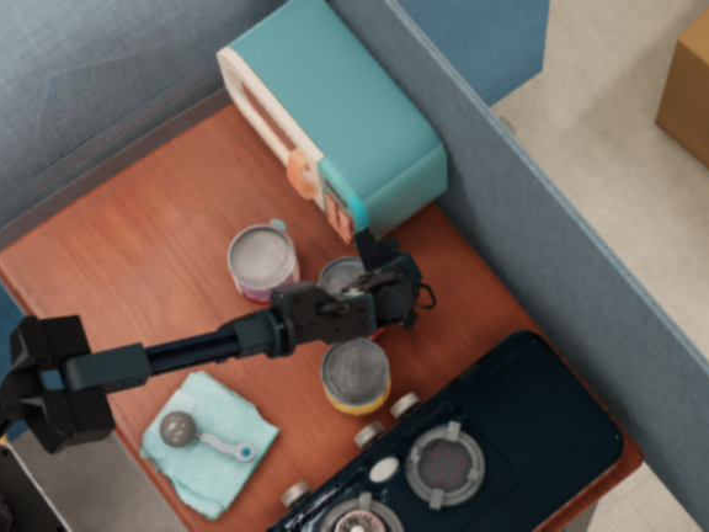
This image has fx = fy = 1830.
3D distance between the light turquoise folded cloth located at (234,419) and pixel (312,38)	37 cm
depth at the grey round utensil located at (181,430)	173 cm
farther target (pixel (703,488), pixel (699,338))	pixel (699,338)
the pineapple can located at (361,382) range from camera	171 cm
